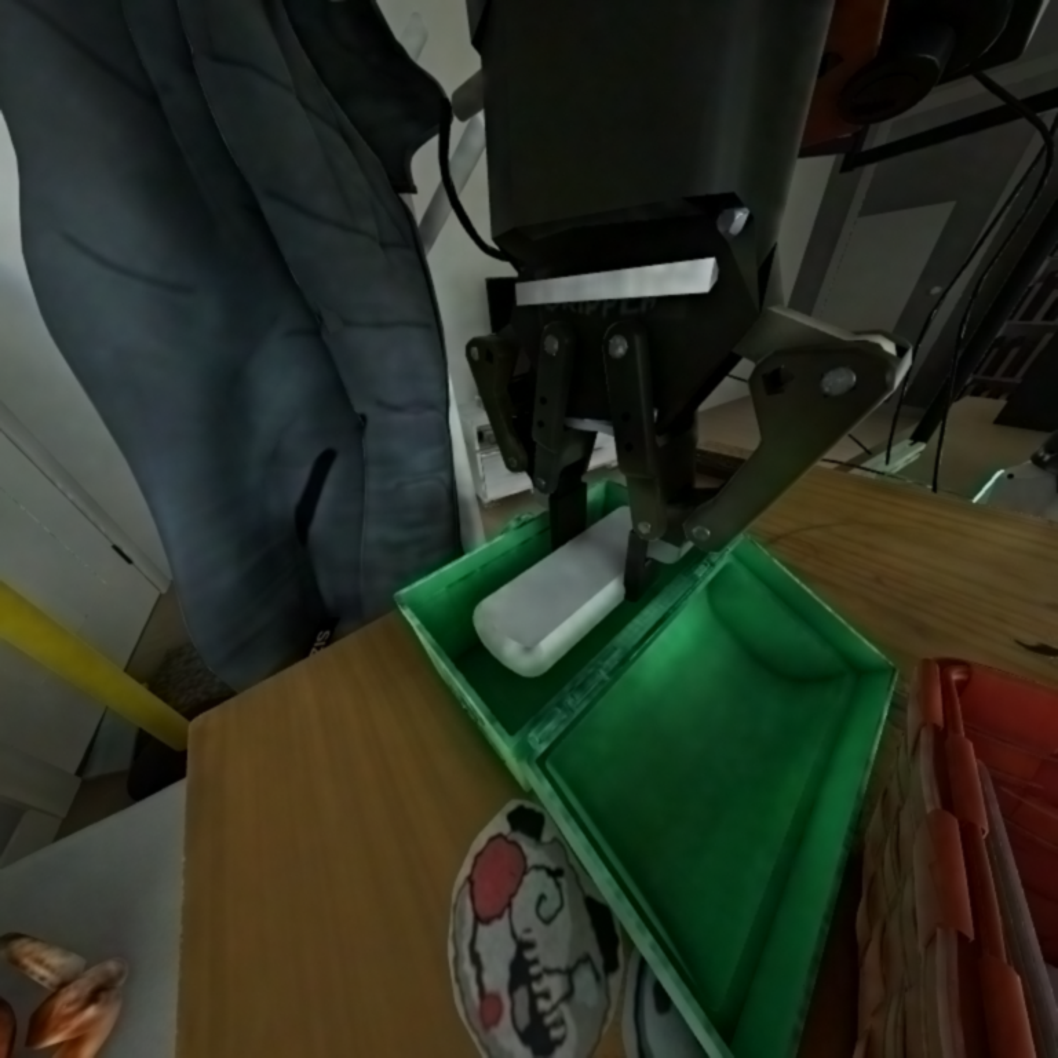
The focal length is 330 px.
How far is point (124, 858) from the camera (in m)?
0.520
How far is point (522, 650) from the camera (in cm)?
11.7
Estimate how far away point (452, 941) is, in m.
0.101
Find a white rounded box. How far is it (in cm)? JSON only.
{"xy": [579, 591], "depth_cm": 13.6}
